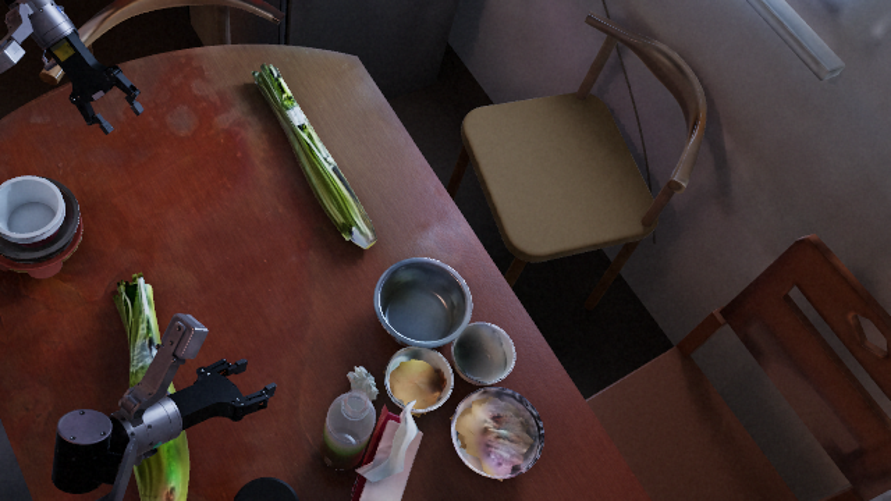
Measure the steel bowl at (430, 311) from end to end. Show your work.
Physical span ≈ 16.9 cm
Edges: (373, 302), (471, 302)
Span in the image = 471 - 373 = 98 px
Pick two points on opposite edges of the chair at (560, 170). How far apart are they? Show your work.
Physical span ≈ 58.2 cm
Edges: (505, 244), (659, 43)
Span in the image = √((659 - 505)² + (244 - 43)²) = 253 px
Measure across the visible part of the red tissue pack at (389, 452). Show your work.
Physical span ≈ 7.2 cm
Edges: (369, 446), (413, 460)
Span in the image = √((413 - 369)² + (460 - 446)²) = 46 px
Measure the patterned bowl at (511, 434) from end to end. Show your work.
Physical span ≈ 15.3 cm
Edges: (463, 398), (531, 466)
Span in the image = √((531 - 463)² + (466 - 398)²) = 96 px
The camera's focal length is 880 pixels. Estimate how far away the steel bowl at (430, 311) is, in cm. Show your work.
Depth = focal length × physical span / span in the image = 880 × 16.9 / 98 = 151.8 cm
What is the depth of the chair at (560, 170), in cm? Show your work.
Depth = focal length × physical span / span in the image = 880 × 58.2 / 253 = 202.4 cm
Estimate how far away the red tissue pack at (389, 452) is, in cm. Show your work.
Depth = focal length × physical span / span in the image = 880 × 7.2 / 46 = 137.7 cm
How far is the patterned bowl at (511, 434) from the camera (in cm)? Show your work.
Depth = focal length × physical span / span in the image = 880 × 15.3 / 96 = 140.2 cm
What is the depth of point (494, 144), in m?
2.17
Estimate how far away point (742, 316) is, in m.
1.79
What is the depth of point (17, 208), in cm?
145.7
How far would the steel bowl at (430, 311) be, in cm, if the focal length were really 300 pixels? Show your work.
Depth = focal length × physical span / span in the image = 300 × 16.9 / 98 = 51.7 cm
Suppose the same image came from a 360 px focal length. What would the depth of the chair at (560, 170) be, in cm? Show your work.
Depth = focal length × physical span / span in the image = 360 × 58.2 / 253 = 82.8 cm
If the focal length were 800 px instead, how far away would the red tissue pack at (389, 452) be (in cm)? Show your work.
Depth = focal length × physical span / span in the image = 800 × 7.2 / 46 = 125.2 cm
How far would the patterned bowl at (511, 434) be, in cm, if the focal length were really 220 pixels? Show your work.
Depth = focal length × physical span / span in the image = 220 × 15.3 / 96 = 35.1 cm
